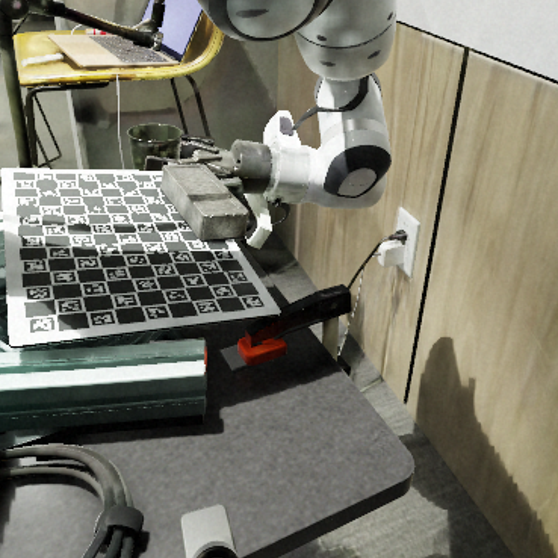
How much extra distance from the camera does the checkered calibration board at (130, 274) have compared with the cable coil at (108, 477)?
about 12 cm
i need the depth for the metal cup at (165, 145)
about 75 cm
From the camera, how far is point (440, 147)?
about 110 cm
